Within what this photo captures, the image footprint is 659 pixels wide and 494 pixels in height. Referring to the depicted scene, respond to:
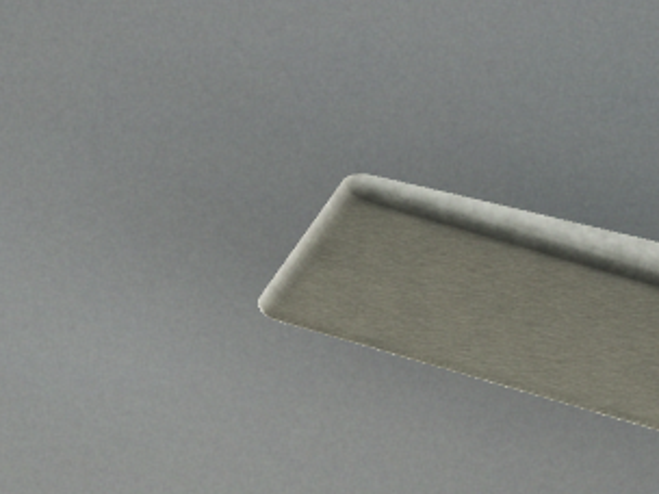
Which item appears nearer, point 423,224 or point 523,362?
point 423,224

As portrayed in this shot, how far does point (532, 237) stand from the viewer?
24.70 inches

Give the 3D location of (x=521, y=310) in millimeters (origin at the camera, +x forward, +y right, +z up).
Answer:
(658, 41, -14)

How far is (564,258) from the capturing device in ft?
2.069

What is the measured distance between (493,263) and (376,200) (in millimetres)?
32

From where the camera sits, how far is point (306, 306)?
0.677m

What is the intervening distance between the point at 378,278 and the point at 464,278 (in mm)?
20

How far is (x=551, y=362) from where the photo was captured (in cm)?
68.0

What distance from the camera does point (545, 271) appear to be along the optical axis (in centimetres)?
63.8

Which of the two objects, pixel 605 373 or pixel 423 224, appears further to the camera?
pixel 605 373

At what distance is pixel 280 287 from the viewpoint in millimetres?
673

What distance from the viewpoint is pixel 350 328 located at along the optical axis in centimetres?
68.4

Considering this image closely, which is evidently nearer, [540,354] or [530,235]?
[530,235]

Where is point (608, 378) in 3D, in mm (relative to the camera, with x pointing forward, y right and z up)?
(681, 61, -29)

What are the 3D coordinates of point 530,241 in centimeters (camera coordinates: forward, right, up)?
(62.8, 4.0, 0.1)

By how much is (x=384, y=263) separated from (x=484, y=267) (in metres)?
0.022

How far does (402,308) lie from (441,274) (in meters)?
0.023

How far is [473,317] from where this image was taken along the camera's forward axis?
66.5cm

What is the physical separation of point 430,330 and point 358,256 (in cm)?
3.6

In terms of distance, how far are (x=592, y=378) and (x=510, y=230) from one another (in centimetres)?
6.8

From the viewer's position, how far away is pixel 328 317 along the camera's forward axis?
0.680 m
